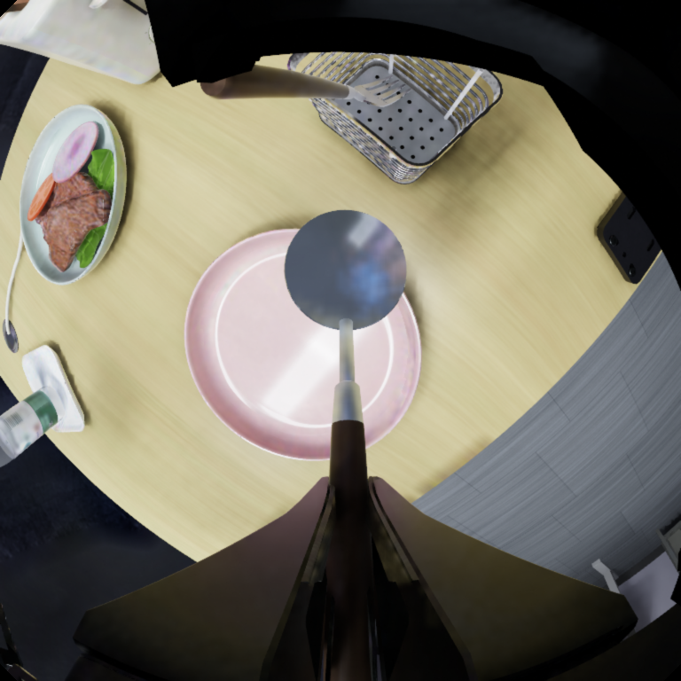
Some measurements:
[request] For this image, determine the depth of the brown cutlet at (66, 235).
[reply] Roughly 25.3 centimeters.
[request] Okay, the silver wire cutlery holder at (392, 134) versus the fork at (270, 82): which one's closer to the camera?
[reply] The fork.
[request] Which is closer: the clear water bottle at (47, 413), the onion slice at (69, 160)?
[reply] The onion slice.
[request] how far the silver wire cutlery holder at (392, 134) from the white square dish at (39, 359)
[reply] Roughly 56.8 centimeters.
[request] Tell me the distance from the viewpoint to the spoon at (345, 285).
[reply] Roughly 12.7 centimeters.
[request] depth of point (594, 310)
[reply] Roughly 24.2 centimeters.
